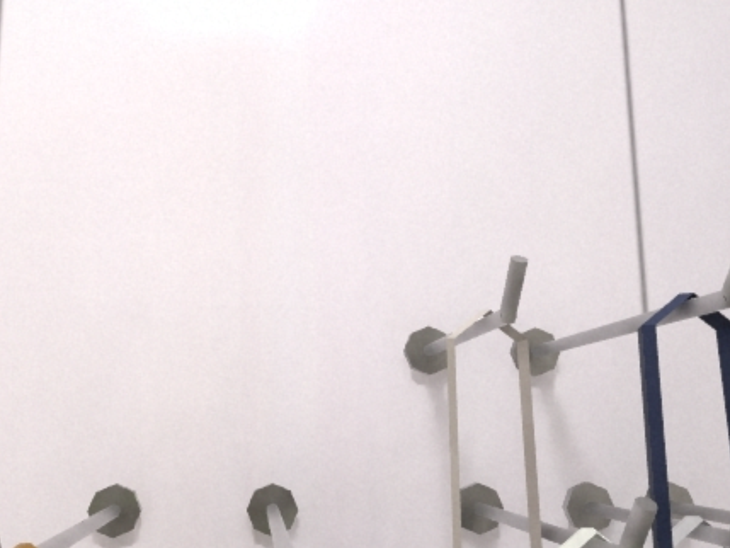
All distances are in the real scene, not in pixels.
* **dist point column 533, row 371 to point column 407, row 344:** 85 millimetres
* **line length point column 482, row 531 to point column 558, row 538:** 122 millimetres
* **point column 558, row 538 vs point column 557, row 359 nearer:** Point column 558, row 538
